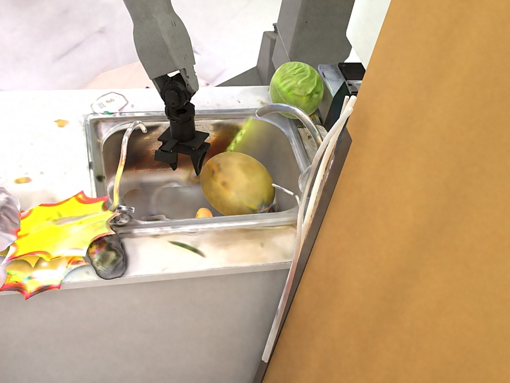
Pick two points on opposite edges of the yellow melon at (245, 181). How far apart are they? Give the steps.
Actual size ≈ 18.0 cm
Endpoints: (201, 185), (273, 180)
Size in the image = √((273 − 201)² + (185 − 180)²) = 72 px
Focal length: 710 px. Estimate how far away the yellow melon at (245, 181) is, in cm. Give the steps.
Distance from the camera = focal length × actual size ÷ size in the image = 710 × 18.0 ÷ 72 = 177.5 cm
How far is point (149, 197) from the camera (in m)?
1.81
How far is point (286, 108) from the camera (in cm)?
145.0
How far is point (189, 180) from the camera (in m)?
1.87
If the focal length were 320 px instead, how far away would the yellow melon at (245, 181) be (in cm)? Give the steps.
Distance from the camera = focal length × actual size ÷ size in the image = 320 × 18.0 ÷ 72 = 80.0 cm
